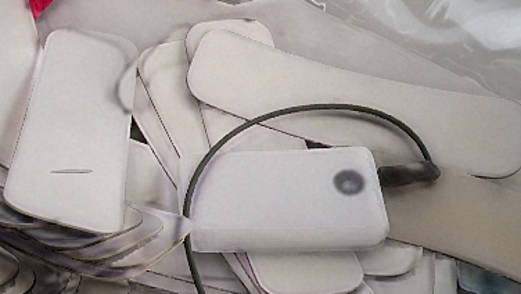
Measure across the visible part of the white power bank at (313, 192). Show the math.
Real size ≈ 7.0 cm
Endpoints: (313, 149), (315, 250)
Apparent size = sqrt((315 - 313)^2 + (250 - 149)^2) = 101 px
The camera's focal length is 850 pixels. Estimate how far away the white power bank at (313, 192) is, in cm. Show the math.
Distance from the camera = focal length * real size / apparent size = 850 * 7.0 / 101 = 58.9 cm
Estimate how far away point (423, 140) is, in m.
0.62
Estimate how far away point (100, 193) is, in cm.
52.3
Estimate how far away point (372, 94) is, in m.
0.65
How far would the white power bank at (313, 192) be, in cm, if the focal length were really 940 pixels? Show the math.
Distance from the camera = focal length * real size / apparent size = 940 * 7.0 / 101 = 65.1 cm
